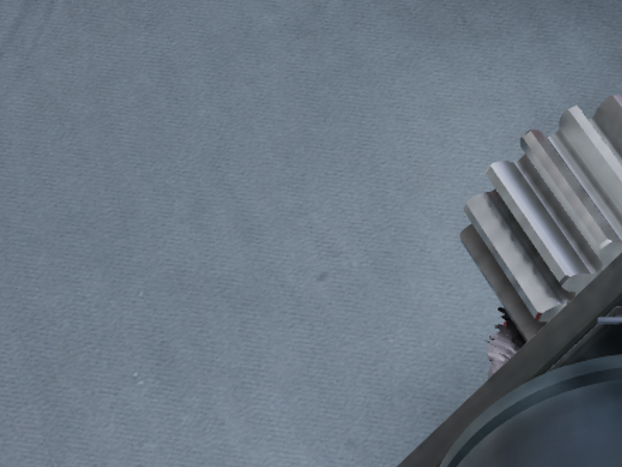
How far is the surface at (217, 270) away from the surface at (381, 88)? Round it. Roughly 3 in
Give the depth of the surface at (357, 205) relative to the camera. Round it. Roughly 17 in
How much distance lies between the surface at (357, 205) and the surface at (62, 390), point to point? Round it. Roughly 4 in
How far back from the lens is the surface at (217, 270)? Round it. Roughly 16 in
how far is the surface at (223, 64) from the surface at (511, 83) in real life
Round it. Roughly 3 in
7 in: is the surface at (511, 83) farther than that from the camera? Yes
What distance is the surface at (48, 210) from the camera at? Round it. Roughly 17 in
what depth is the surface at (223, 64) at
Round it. Roughly 18 in
